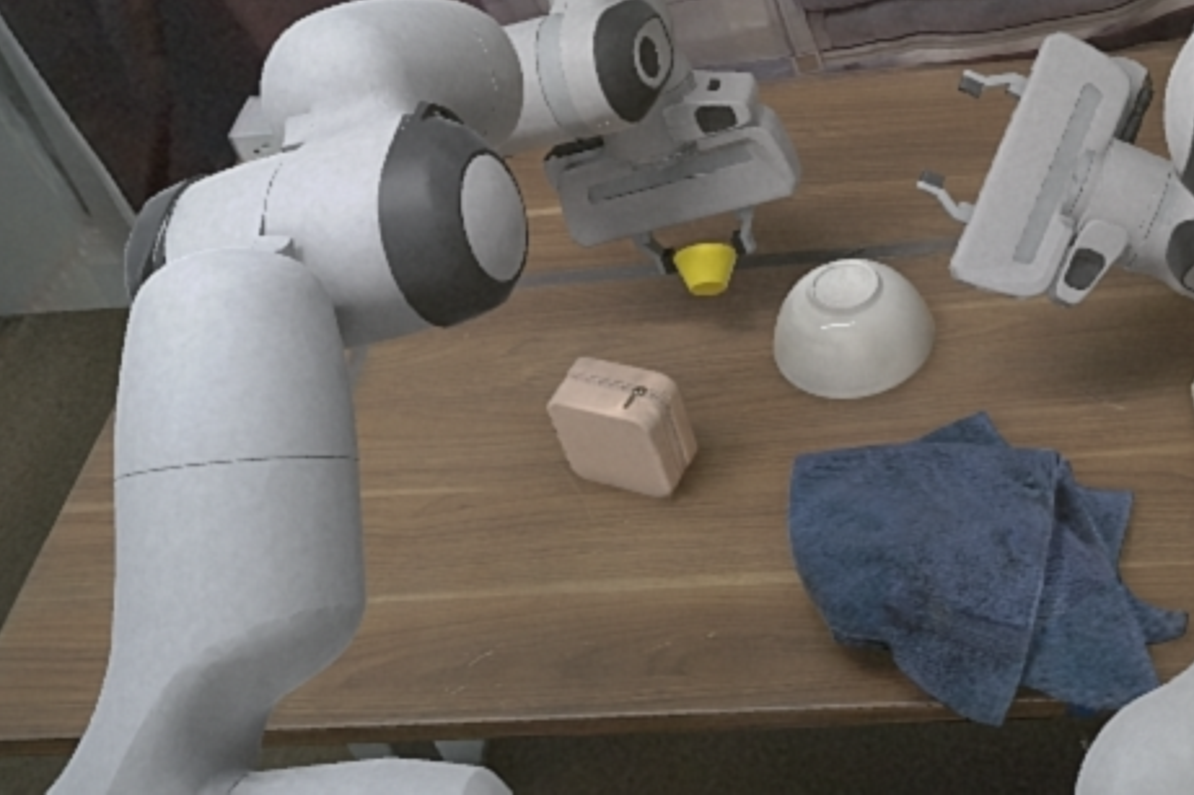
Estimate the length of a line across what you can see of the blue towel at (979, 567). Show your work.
Actual size: about 31.0 cm
Edges: (792, 464), (1152, 662)
Apparent size = sqrt((1152 - 792)^2 + (662 - 464)^2) = 411 px
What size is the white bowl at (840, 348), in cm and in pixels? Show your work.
Actual size: about 13.5 cm
Edges: (774, 328), (934, 328)
Apparent size = 934 - 774 = 160 px
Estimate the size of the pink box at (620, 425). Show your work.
Actual size: about 12.4 cm
Edges: (546, 407), (696, 444)
Apparent size = sqrt((696 - 546)^2 + (444 - 407)^2) = 154 px
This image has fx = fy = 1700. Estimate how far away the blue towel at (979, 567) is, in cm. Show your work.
Depth = focal length * actual size / apparent size = 1700 * 31.0 / 411 = 128.2 cm
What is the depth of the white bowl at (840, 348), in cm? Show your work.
Depth = focal length * actual size / apparent size = 1700 * 13.5 / 160 = 143.4 cm
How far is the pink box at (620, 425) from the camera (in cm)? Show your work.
Depth = focal length * actual size / apparent size = 1700 * 12.4 / 154 = 136.9 cm
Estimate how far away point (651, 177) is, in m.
1.40
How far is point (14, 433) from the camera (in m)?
2.81
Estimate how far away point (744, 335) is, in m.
1.49
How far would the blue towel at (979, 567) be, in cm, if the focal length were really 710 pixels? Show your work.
Depth = focal length * actual size / apparent size = 710 * 31.0 / 411 = 53.6 cm
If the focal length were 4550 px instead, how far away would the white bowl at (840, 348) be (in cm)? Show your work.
Depth = focal length * actual size / apparent size = 4550 * 13.5 / 160 = 383.9 cm
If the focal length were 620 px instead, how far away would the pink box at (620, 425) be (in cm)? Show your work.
Depth = focal length * actual size / apparent size = 620 * 12.4 / 154 = 49.9 cm
